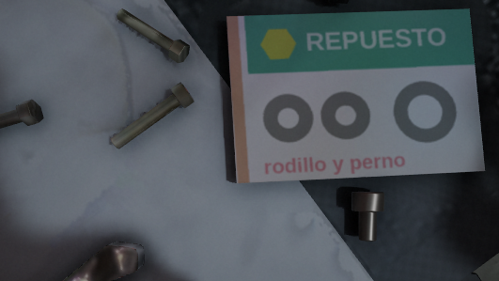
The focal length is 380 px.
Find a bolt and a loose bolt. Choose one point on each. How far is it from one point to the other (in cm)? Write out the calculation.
Bolt: at (179, 94), depth ~ 14.9 cm
Loose bolt: at (174, 53), depth ~ 15.0 cm
Gap across the image ~ 1.7 cm
Depth gap = 15.0 - 14.9 = 0.1 cm
Straight-line distance = sqrt(gap across the image**2 + depth gap**2) = sqrt(1.7**2 + 0.1**2) = 1.7 cm
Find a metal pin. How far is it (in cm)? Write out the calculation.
Position in the image: (373, 203)
Opposite edges: (367, 191), (367, 241)
Apparent size = 241 - 191 = 50 px
Physical size ~ 2.0 cm
Depth = focal length * physical size / apparent size = 380 * 2.0 / 50 = 15.2 cm
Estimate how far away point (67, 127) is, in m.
0.155
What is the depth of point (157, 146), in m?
0.157
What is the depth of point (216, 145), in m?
0.158
